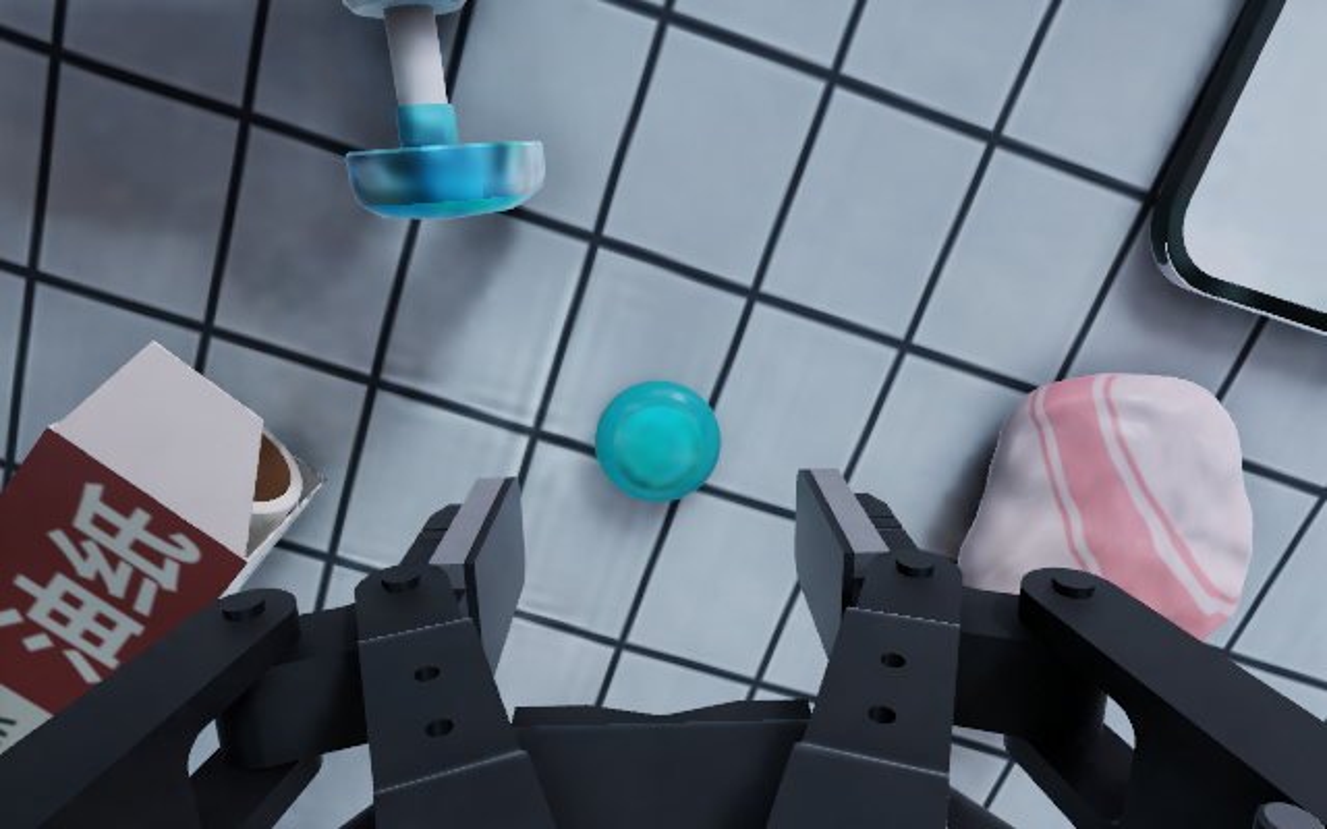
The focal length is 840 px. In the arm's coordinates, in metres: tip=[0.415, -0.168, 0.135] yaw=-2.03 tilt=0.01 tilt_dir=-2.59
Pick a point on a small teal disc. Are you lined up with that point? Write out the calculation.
Small teal disc: pixel (645, 419)
Where the gripper would land: (656, 457)
Gap right in the picture ≈ -0.002 m
Gap up in the picture ≈ 0.009 m
Picture right, in the arm's axes = (cos(yaw), sin(yaw)) = (cos(-2.03), sin(-2.03)) = (-0.443, -0.896)
Picture up, in the arm's axes = (-sin(yaw), cos(yaw)) = (0.896, -0.443)
Move = gap right × picture right + gap up × picture up = -0.002 × (-0.443, -0.896) + 0.009 × (0.896, -0.443) = (0.009, -0.002) m
Target = tip + move = (0.415, -0.168) + (0.009, -0.002) = (0.424, -0.170) m
Length of the move = √(0.009² + (-0.002)²) = 0.009 m
Lined up (within 0.02 m)? 0.009 < 0.02, so yes
